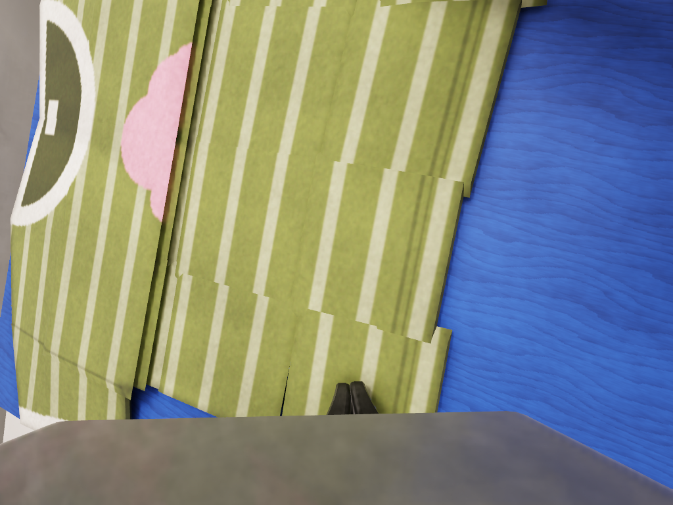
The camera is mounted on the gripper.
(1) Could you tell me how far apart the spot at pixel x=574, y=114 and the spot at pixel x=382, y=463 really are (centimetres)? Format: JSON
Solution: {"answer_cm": 16.1}
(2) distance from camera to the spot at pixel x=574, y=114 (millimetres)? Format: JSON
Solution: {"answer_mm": 132}
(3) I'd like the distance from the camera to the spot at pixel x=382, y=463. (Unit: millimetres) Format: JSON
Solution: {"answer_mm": 29}
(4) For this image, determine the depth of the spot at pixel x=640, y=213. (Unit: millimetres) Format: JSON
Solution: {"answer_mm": 126}
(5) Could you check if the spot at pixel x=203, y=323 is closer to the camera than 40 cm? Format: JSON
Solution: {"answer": true}
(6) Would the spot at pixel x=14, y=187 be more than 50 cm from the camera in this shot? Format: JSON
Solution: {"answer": true}
